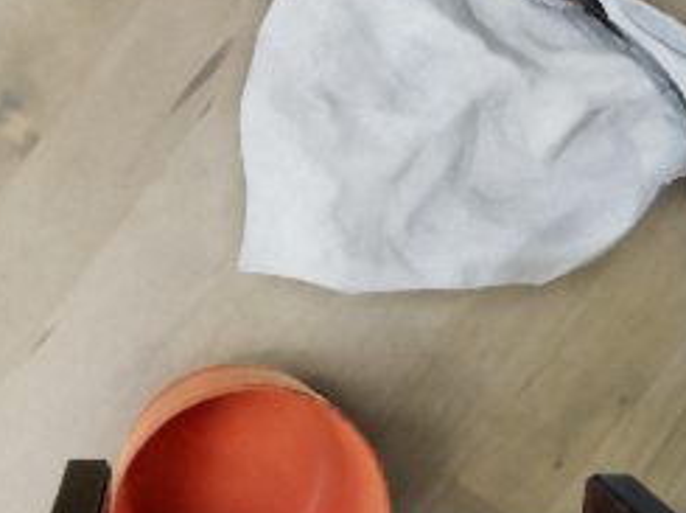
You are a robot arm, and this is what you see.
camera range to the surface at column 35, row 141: 246mm
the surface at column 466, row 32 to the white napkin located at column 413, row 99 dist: 24mm
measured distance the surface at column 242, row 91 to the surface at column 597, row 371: 145mm
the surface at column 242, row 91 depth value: 260mm
